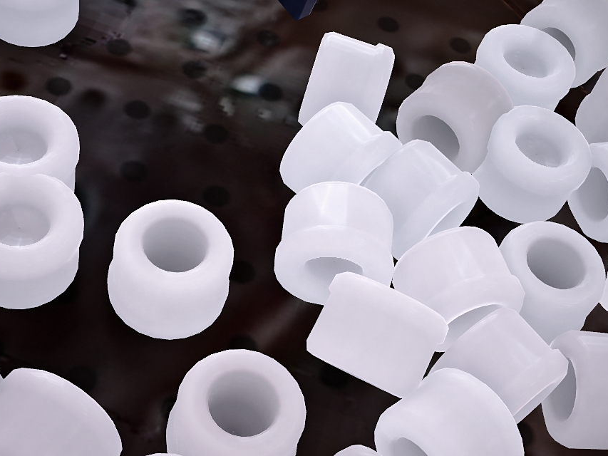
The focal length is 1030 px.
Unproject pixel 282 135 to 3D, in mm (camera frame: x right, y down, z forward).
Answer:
(-5, -21, 240)

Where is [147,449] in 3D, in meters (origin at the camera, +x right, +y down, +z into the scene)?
(-0.028, 0.040, 0.188)

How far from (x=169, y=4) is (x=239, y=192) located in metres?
0.06

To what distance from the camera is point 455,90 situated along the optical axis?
9.05 inches

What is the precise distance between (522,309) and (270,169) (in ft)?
0.21

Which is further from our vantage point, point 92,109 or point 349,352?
point 92,109

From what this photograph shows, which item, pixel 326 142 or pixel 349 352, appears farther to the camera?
pixel 326 142

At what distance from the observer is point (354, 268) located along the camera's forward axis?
8.30 inches

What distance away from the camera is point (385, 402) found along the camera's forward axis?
0.668ft

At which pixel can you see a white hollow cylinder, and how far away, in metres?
(350, 333), 0.187 metres

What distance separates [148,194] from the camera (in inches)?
8.74

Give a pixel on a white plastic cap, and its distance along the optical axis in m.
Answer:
(6,249), 0.187 m

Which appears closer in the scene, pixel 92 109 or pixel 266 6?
pixel 92 109

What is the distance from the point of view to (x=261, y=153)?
0.23 m

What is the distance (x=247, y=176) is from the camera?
0.757ft

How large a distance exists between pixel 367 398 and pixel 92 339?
0.180 feet

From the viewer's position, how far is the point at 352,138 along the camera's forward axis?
215mm

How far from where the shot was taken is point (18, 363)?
193 mm
